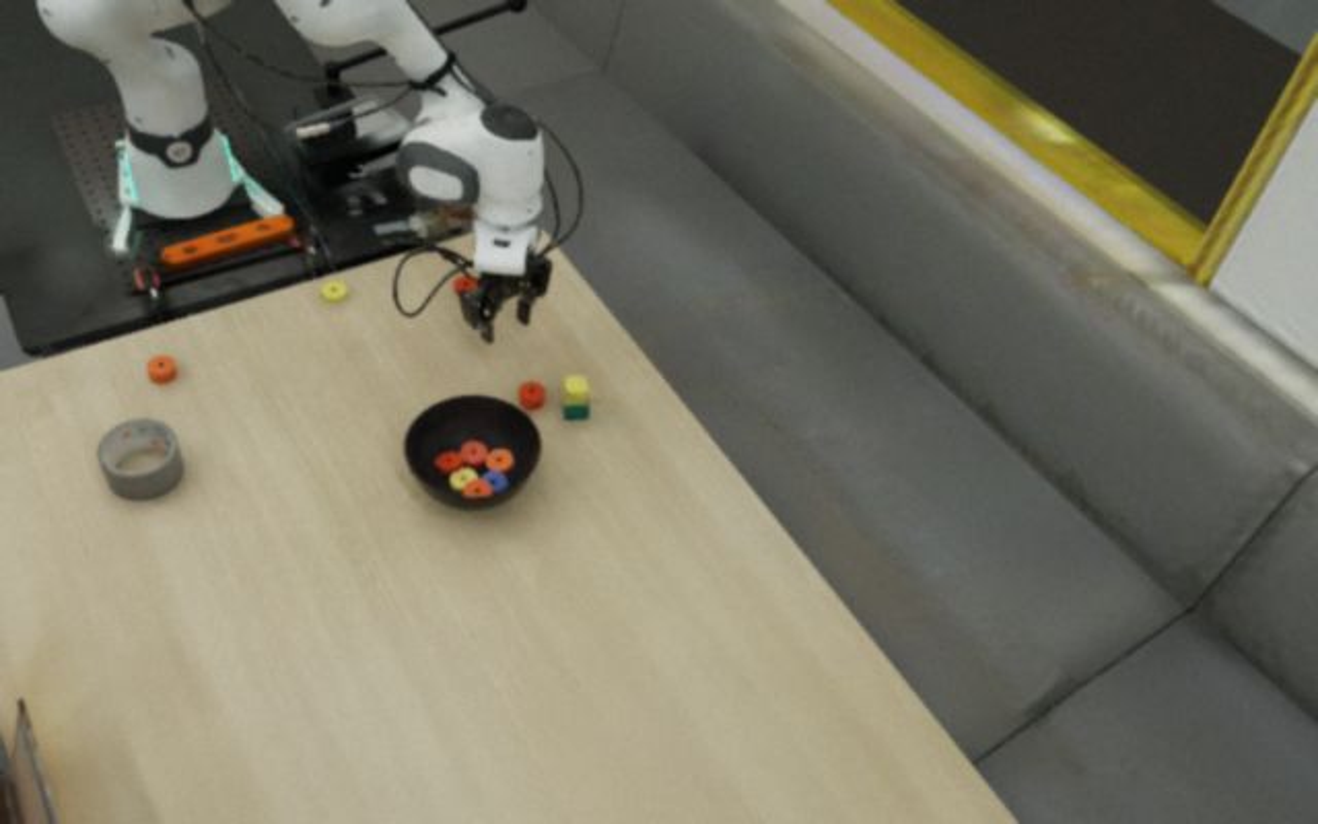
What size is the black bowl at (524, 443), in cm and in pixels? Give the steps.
True size: about 17.0 cm
Edges: (403, 454), (539, 454)
Size in the image = 539 - 403 = 136 px
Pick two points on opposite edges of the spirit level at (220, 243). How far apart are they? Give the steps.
True size: about 19.3 cm
Edges: (163, 261), (291, 223)
Size in the image = sqrt((291 - 163)^2 + (261 - 223)^2) = 134 px
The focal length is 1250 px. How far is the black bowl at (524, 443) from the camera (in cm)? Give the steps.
Depth = focal length * true size / size in the image = 1250 * 17.0 / 136 = 156.2 cm
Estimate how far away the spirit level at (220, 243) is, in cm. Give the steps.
Depth = focal length * true size / size in the image = 1250 * 19.3 / 134 = 180.0 cm
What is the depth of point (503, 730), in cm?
138.6
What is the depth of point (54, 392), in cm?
164.7
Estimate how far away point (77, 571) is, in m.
1.47
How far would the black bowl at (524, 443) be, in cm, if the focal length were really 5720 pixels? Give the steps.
Depth = focal length * true size / size in the image = 5720 * 17.0 / 136 = 715.0 cm
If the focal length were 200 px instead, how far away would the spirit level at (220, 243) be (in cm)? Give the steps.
Depth = focal length * true size / size in the image = 200 * 19.3 / 134 = 28.8 cm
